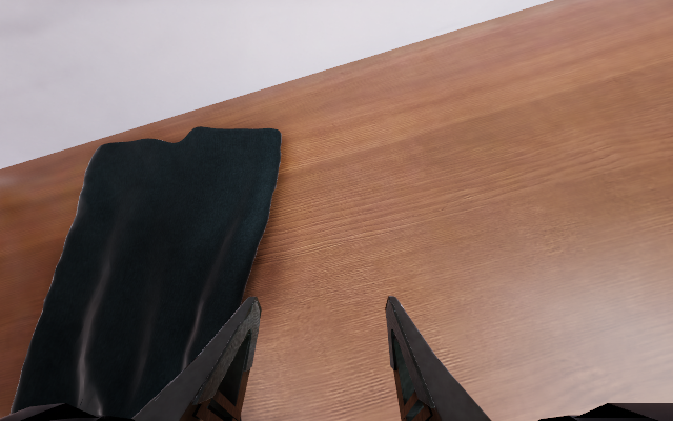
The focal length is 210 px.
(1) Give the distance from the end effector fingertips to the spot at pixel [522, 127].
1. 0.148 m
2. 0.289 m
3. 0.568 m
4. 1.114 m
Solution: 2
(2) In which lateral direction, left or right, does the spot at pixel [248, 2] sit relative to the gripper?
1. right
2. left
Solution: 2
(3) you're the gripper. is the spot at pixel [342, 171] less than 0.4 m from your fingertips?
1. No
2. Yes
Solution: 2
